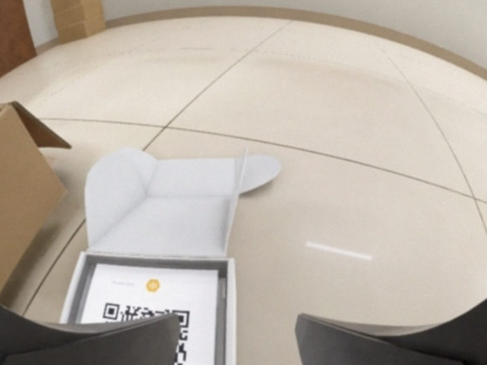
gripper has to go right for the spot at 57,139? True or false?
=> false
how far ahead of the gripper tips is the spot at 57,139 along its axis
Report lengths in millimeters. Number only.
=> 234
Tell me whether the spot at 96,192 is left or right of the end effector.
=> left
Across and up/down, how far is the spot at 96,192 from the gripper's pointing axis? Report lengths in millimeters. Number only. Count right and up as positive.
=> [-133, 16]
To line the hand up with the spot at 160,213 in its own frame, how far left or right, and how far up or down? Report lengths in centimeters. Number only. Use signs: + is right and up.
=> [-8.5, -2.4]
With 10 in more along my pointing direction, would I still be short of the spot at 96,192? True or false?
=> false
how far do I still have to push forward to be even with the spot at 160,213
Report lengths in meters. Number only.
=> 0.162
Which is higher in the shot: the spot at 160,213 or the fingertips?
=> the spot at 160,213
